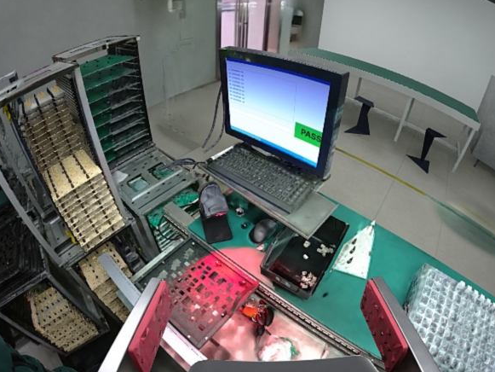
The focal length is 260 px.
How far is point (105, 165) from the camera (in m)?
0.66
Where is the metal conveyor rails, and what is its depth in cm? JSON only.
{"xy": [175, 212], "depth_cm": 83.7}
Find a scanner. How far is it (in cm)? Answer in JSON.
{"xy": [215, 230], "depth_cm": 77.5}
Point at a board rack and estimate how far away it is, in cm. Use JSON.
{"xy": [61, 242], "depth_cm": 72.7}
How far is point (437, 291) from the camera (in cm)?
57.2
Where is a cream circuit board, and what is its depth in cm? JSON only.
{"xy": [76, 177], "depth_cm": 60.1}
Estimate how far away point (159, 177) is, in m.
1.14
